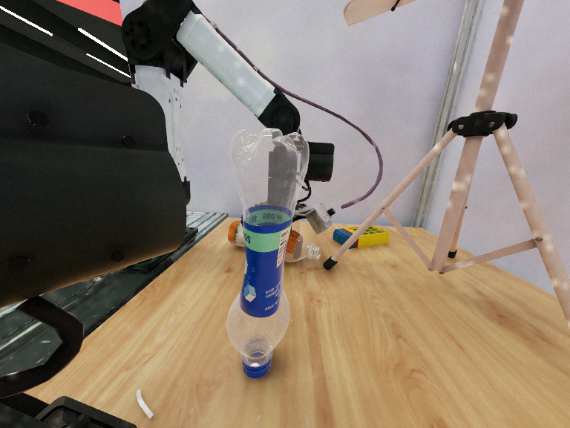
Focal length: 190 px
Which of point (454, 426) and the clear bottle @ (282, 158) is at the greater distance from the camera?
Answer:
The more distant is point (454, 426).
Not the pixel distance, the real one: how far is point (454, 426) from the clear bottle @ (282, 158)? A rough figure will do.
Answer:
Best guess: 26 cm.
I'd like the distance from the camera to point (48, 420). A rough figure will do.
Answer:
The camera is 9 cm from point (48, 420).
